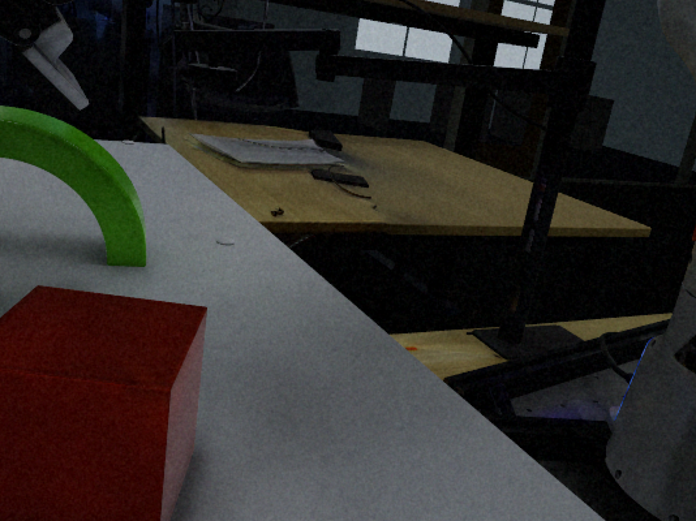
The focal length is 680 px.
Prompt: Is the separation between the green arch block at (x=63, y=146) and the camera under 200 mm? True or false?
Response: false

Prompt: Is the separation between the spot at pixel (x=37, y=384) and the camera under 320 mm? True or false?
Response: true

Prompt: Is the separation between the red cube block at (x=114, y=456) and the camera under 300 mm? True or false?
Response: true

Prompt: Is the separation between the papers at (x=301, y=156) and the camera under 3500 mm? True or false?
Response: true

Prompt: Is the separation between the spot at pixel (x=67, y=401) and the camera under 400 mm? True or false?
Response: true

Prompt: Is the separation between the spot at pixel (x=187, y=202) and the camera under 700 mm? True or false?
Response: true

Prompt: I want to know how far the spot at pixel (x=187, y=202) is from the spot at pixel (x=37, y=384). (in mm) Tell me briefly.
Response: Looks like 355 mm.

